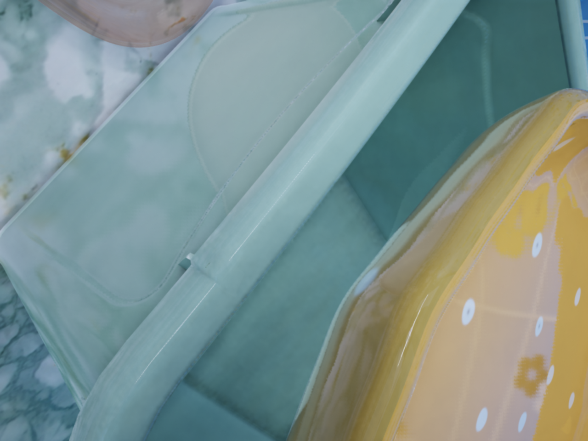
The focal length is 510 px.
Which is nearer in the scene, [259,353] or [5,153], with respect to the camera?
[5,153]

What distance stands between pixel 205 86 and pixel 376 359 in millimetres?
198

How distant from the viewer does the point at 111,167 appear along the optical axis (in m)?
0.237

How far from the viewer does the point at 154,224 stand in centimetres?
18.0

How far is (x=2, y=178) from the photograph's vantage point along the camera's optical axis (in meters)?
0.259

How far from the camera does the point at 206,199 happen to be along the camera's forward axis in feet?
0.566

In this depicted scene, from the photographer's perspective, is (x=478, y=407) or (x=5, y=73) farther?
(x=5, y=73)

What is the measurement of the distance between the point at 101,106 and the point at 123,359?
20.3 cm

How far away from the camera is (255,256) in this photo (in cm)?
12.4

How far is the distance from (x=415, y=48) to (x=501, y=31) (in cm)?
10.5

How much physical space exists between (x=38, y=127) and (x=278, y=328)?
0.778 ft

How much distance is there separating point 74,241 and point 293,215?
0.385 feet

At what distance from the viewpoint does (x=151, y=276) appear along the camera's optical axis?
0.159 meters

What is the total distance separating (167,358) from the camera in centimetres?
11.5

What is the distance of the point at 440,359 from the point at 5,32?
0.247m

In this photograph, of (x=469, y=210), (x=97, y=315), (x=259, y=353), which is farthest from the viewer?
(x=259, y=353)

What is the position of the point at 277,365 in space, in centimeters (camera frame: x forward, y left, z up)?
(42.9, 1.4, -12.1)

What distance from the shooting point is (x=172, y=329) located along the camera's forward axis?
0.380 ft

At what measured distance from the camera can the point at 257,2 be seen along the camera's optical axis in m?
0.270

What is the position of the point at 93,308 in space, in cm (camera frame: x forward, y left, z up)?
(16.3, 6.3, -2.8)

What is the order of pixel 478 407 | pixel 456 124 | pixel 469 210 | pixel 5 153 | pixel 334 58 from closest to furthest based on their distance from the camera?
pixel 469 210 → pixel 478 407 → pixel 334 58 → pixel 5 153 → pixel 456 124

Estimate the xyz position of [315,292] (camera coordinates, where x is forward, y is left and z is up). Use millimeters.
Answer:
(438, -19, -61)

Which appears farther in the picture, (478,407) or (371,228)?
(371,228)
